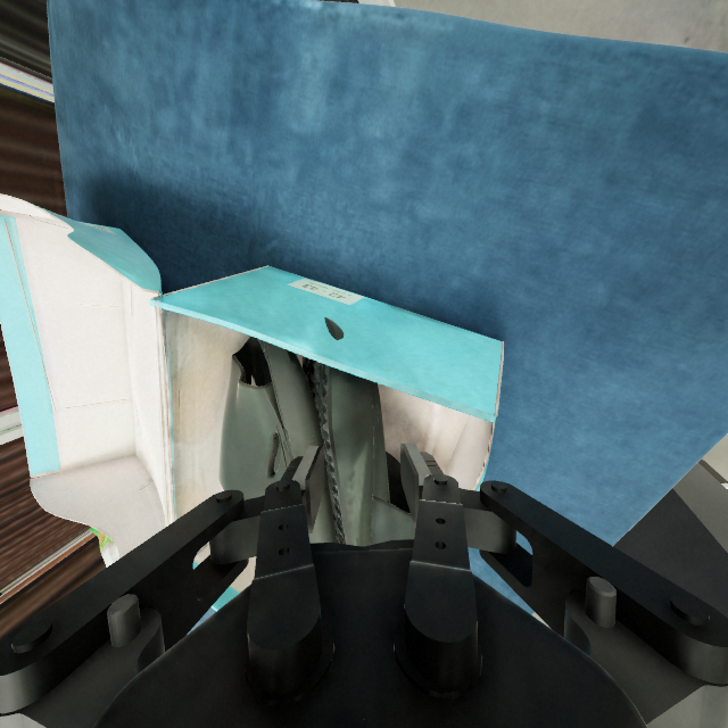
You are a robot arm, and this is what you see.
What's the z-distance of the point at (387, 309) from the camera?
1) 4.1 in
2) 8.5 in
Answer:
2) 8.5 in
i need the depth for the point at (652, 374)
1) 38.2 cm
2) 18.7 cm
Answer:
2) 18.7 cm
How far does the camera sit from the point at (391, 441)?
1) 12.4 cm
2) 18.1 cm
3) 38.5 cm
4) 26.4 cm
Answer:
4) 26.4 cm
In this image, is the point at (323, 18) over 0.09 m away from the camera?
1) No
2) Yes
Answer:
2) Yes
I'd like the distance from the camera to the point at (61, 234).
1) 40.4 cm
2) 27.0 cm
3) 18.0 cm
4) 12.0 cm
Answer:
2) 27.0 cm
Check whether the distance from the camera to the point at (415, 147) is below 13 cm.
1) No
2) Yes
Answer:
1) No
